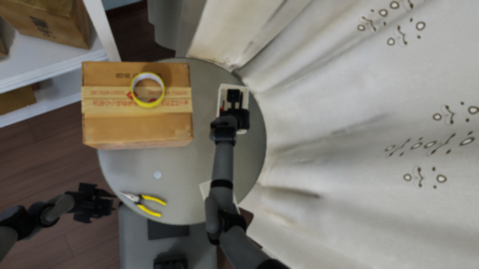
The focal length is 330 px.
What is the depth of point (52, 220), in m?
0.777
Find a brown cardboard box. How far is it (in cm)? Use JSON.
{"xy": [106, 104], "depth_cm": 86.2}
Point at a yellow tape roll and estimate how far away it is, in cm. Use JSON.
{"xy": [140, 75], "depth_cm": 85.5}
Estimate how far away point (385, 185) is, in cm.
53.0
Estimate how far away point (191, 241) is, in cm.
166.7
